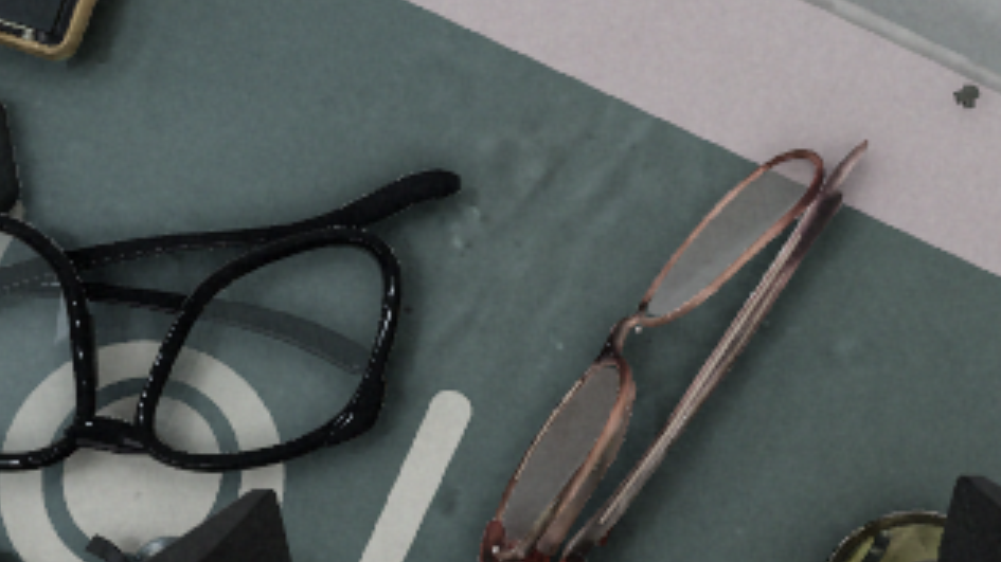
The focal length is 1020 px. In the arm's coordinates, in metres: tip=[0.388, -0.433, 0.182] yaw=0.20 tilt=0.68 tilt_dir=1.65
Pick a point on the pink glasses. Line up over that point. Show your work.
Pink glasses: pixel (548, 496)
Where the gripper would land: (549, 491)
Offset right in the picture ~ 0.000 m
Offset up in the picture ~ -0.001 m
Picture right, in the arm's axes = (cos(yaw), sin(yaw)) = (cos(0.20), sin(0.20)) = (0.980, 0.199)
Picture up, in the arm's axes = (-sin(yaw), cos(yaw)) = (-0.199, 0.980)
Move = offset right * picture right + offset up * picture up = 0.000 * (0.980, 0.199) + (-0.001) * (-0.199, 0.980) = (0.000, -0.001) m
Target = tip + move = (0.388, -0.433) + (0.000, -0.001) = (0.388, -0.434) m
Distance to move = sqrt(0.000**2 + (-0.001)**2) = 0.001 m
Already lined up (within 0.02 m)? 0.001 < 0.02, so yes
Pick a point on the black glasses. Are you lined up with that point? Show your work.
Black glasses: pixel (224, 382)
Where the gripper would land: (549, 491)
Offset right in the picture ~ -0.084 m
Offset up in the picture ~ 0.028 m
Picture right, in the arm's axes = (cos(yaw), sin(yaw)) = (cos(0.20), sin(0.20)) = (0.980, 0.199)
Picture up, in the arm's axes = (-sin(yaw), cos(yaw)) = (-0.199, 0.980)
Move = offset right * picture right + offset up * picture up = -0.084 * (0.980, 0.199) + 0.028 * (-0.199, 0.980) = (-0.088, 0.011) m
Target = tip + move = (0.388, -0.433) + (-0.088, 0.011) = (0.300, -0.422) m
Distance to move = sqrt((-0.088)**2 + 0.011**2) = 0.089 m
Lined up (within 0.02 m)? 0.089 >= 0.02, so no
